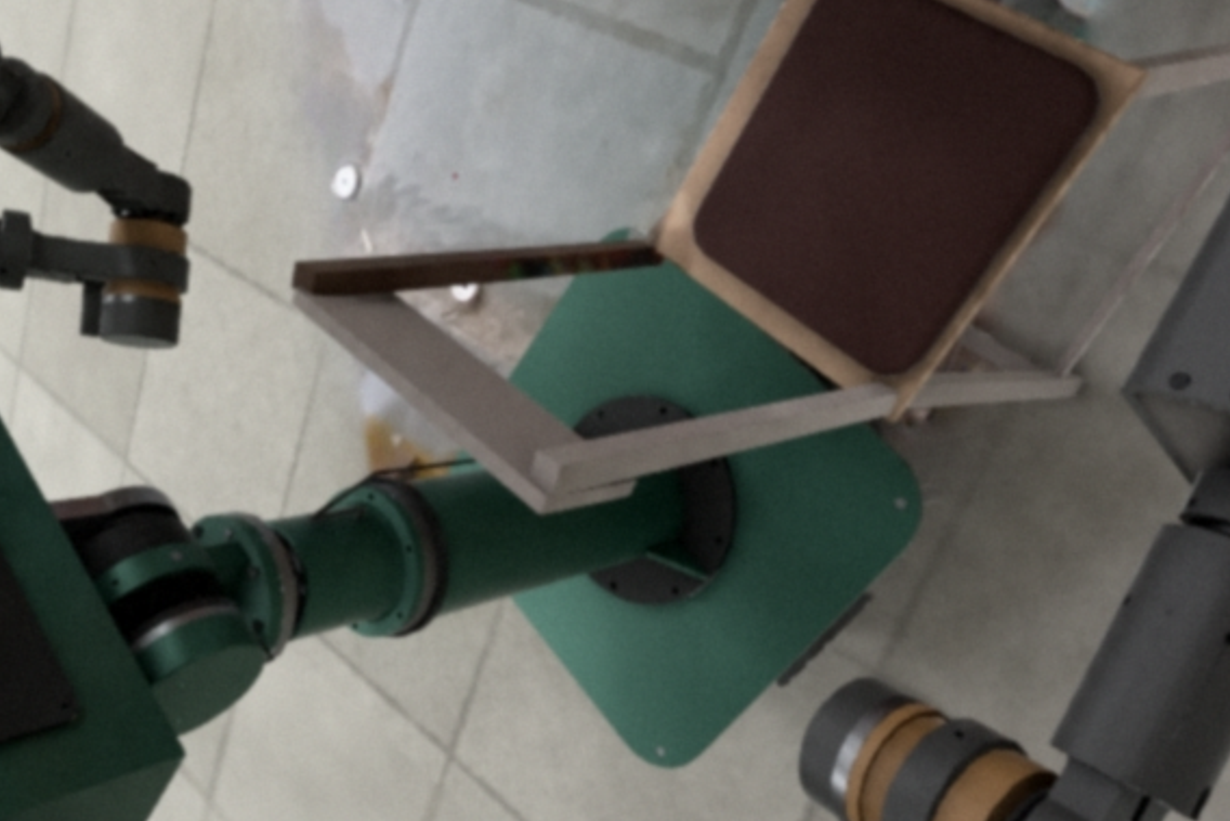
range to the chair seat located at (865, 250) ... 853 mm
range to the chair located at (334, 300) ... 735 mm
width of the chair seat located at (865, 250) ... 238 mm
